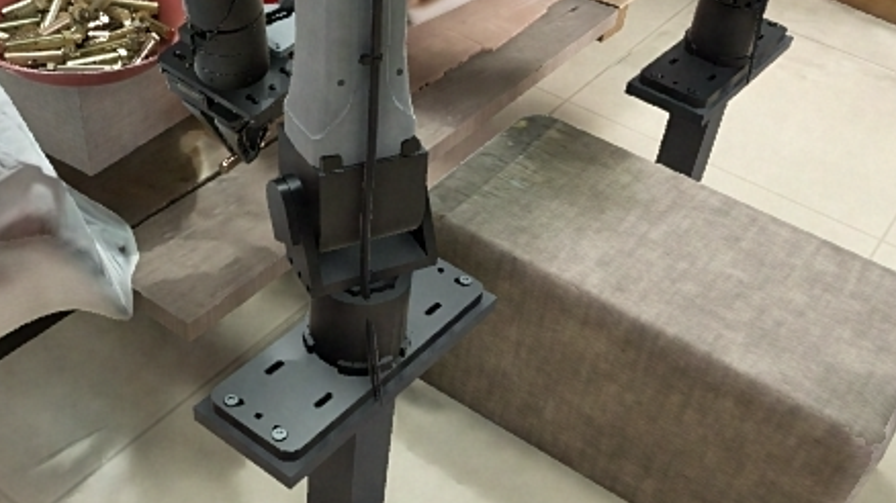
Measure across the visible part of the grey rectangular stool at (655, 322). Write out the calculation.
Physical span ≈ 26.2 cm
Edges: (580, 474), (720, 192)
Span in the image = √((720 − 580)² + (474 − 192)²) = 315 px
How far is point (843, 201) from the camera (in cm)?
119.7
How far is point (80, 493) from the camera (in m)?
0.800
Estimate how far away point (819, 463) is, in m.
0.707
